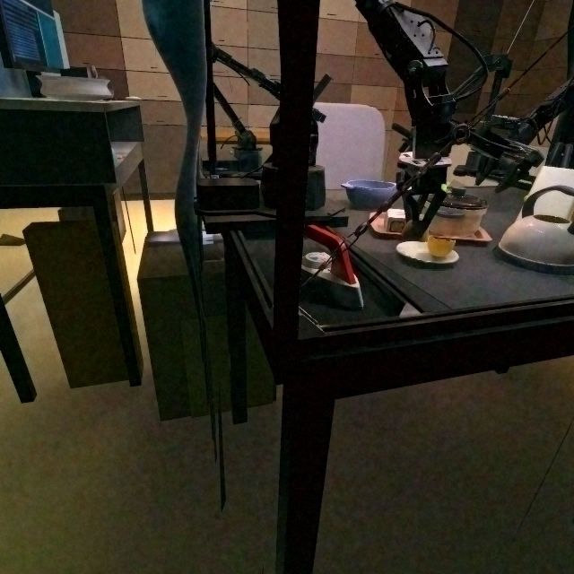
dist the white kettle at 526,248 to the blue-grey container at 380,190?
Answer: 14.0 inches.
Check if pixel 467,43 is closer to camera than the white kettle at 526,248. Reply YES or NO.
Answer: YES.
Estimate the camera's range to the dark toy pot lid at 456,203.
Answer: 26.4 inches.
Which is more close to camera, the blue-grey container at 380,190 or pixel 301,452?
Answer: Pixel 301,452.
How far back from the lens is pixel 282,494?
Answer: 20.1 inches.
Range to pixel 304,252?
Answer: 24.1 inches.
